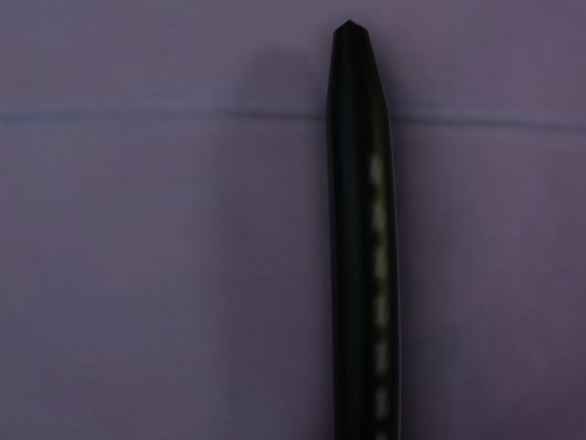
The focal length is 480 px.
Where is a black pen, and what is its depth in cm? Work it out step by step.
Pixel: (361, 398)
Endpoints: (331, 345), (400, 344)
Apparent size = sqrt((400 - 331)^2 + (345 - 344)^2) = 69 px
Actual size ≈ 1.0 cm
Distance from the camera = focal length * actual size / apparent size = 480 * 1.0 / 69 = 7.0 cm
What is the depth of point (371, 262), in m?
0.066
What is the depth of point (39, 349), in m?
0.077
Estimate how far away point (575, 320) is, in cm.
7.8
